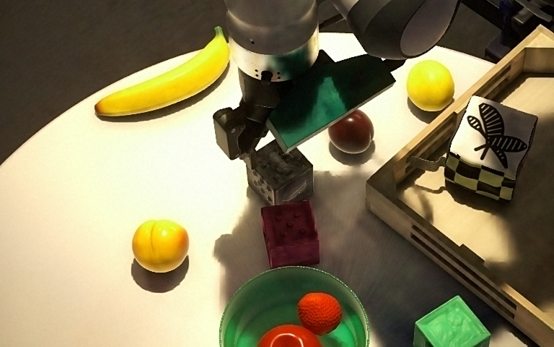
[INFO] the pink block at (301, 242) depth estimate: 155 cm
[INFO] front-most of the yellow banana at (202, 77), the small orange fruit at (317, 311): the small orange fruit
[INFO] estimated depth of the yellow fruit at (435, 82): 166 cm
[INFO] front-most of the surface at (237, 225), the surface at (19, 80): the surface at (237, 225)
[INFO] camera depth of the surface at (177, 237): 156 cm
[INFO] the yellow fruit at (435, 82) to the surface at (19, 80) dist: 161 cm
